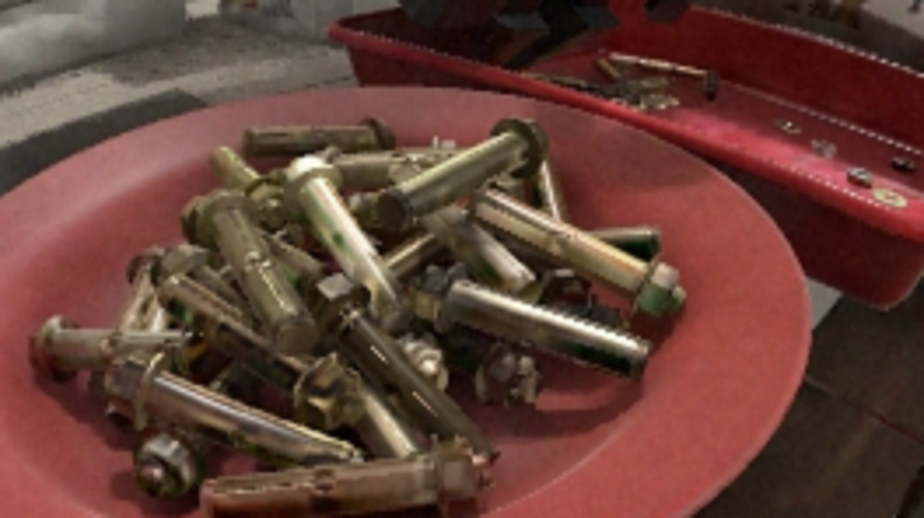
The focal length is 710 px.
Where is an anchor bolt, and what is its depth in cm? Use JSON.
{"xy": [323, 197], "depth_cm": 16.8}
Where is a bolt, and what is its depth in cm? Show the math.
Location: (530, 232)
Opposite edges: (466, 217), (681, 299)
Span in pixels = sqrt((681 - 466)**2 + (299 - 217)**2) = 230 px
True span ~ 5.4 cm
Depth = focal length * true span / span in pixels = 710 * 5.4 / 230 = 16.7 cm
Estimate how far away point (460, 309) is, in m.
0.15
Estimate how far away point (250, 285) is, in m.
0.14
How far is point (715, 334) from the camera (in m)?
0.14
